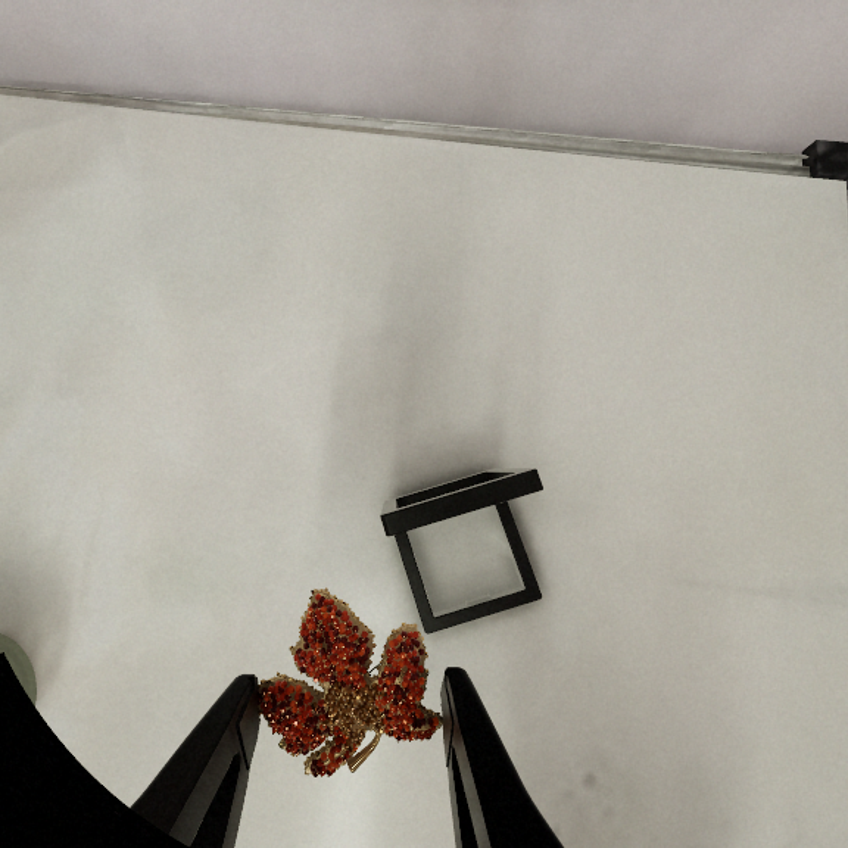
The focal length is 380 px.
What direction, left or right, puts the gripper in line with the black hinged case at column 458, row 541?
Right, I think.
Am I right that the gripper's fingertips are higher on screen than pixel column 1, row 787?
Yes.
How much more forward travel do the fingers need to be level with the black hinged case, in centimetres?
Around 11.5 centimeters to go.
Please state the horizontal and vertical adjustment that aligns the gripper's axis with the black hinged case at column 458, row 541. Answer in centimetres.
Move 5.3 centimeters right and 4.6 centimeters down.
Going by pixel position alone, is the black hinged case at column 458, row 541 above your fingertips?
Yes.
